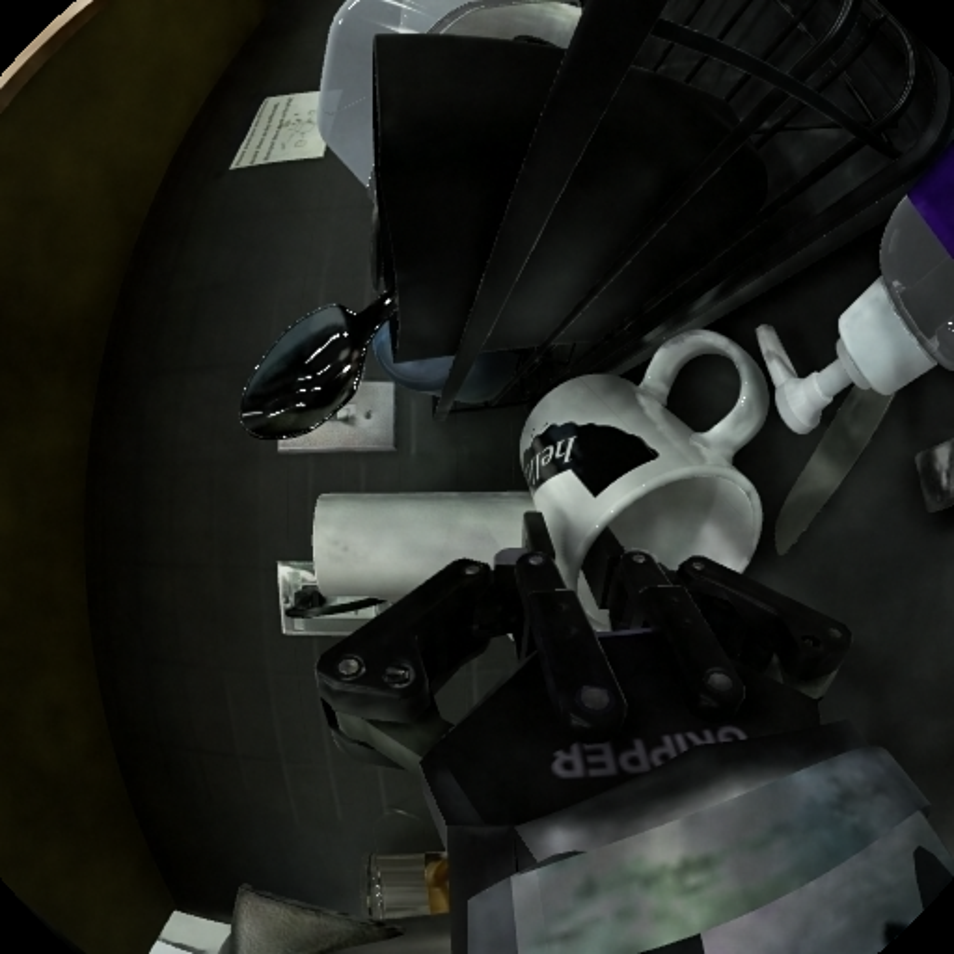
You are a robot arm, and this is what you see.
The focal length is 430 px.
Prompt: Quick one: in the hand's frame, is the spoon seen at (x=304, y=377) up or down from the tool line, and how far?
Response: 0.060 meters up

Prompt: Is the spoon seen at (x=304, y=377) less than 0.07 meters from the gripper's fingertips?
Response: no

